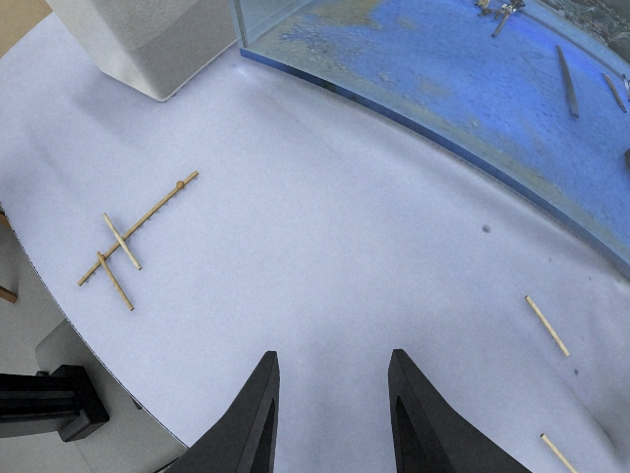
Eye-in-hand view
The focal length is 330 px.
Roughly how far is point (271, 355) from point (274, 372) in the actual scene (mm)? Tell me briefly.
Roughly 5 millimetres in a straight line.

Does point (1, 299) appear closer to the camera than point (104, 258) in this picture? (yes/no)
No.

How much deeper does point (299, 73) sit in the image than point (404, 458) (mm)? Answer in a sentence.
Point (299, 73) is 110 millimetres farther back.

Point (274, 372) vs point (116, 390): is the first one nearer the camera? (yes/no)
Yes.

Give me the depth of point (271, 355). [mm] Tell me briefly.
Close to 94 millimetres.

